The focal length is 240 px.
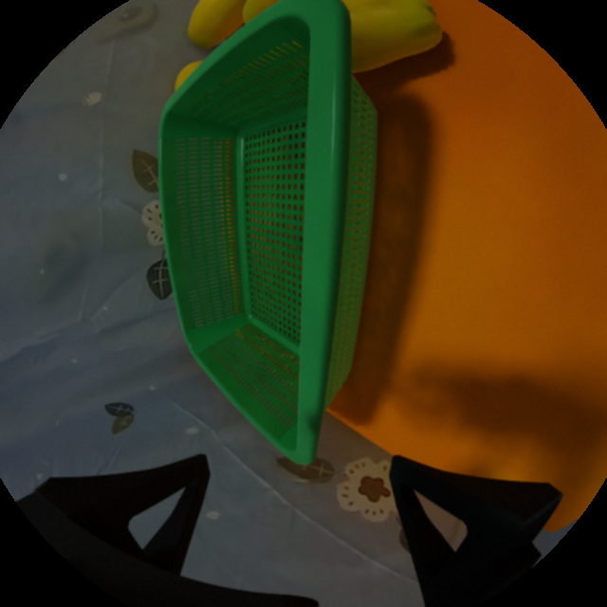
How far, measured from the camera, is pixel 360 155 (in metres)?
0.127

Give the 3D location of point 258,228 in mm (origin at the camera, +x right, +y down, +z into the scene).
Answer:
(-55, -92, 281)

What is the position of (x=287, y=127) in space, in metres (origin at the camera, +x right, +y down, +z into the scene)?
(-0.016, -0.175, 0.196)

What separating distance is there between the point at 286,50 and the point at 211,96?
0.101 meters

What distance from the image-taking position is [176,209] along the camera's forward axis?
0.247 metres

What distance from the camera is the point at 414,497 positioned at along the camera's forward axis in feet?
0.234

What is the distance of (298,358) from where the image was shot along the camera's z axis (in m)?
0.292

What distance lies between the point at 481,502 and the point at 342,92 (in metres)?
0.131

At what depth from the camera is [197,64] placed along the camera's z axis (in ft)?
0.586

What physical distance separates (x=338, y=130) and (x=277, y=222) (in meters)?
0.192

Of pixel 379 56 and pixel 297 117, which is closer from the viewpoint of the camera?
pixel 379 56

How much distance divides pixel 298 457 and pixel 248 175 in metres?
0.308

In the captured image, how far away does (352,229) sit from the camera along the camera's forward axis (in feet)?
0.472

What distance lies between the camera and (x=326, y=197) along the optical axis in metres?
0.082

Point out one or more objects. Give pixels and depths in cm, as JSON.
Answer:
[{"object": "green plastic basket", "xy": [332, 163], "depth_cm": 7.5}]

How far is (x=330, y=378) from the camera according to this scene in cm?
19.2

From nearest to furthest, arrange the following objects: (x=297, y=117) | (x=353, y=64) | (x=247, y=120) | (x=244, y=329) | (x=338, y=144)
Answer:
(x=338, y=144)
(x=353, y=64)
(x=297, y=117)
(x=247, y=120)
(x=244, y=329)

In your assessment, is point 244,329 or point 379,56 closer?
point 379,56
